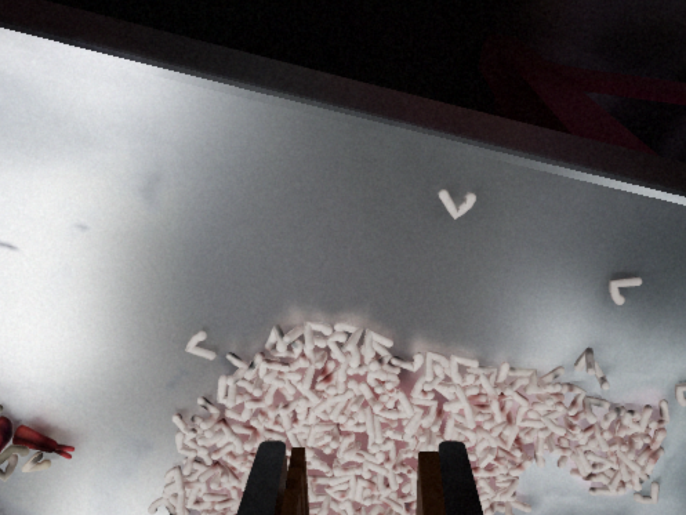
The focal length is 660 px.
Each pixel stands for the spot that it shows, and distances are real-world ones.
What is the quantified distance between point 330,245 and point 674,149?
93.1 centimetres

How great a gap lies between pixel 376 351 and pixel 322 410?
0.069 feet

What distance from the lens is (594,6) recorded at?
851 millimetres

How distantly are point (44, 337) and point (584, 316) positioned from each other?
133 mm

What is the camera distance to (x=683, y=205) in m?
0.144

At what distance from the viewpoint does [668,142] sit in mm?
928

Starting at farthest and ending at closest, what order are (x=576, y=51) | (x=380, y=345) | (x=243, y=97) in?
1. (x=576, y=51)
2. (x=380, y=345)
3. (x=243, y=97)

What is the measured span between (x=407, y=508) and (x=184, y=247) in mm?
96

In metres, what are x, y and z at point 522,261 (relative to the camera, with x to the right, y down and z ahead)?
(0.042, 0.001, 0.152)

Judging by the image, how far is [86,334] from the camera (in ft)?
0.545

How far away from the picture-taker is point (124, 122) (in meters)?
0.141

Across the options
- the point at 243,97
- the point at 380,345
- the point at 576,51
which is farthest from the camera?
the point at 576,51

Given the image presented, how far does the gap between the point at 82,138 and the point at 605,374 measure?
13.6 centimetres

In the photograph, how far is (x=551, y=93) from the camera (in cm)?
68.5

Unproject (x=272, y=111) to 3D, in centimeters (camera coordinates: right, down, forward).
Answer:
(-1.5, -3.1, 13.9)

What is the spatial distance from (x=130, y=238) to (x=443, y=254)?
7.2 centimetres

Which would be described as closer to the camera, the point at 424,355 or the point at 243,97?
the point at 243,97

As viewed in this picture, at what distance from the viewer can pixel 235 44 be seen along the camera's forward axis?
0.896 m

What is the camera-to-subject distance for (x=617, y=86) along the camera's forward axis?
753 millimetres

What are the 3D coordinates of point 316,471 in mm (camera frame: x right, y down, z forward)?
(-7, 59, 184)

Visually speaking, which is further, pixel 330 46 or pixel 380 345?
pixel 330 46

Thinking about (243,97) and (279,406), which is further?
(279,406)

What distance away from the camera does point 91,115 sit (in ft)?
0.463
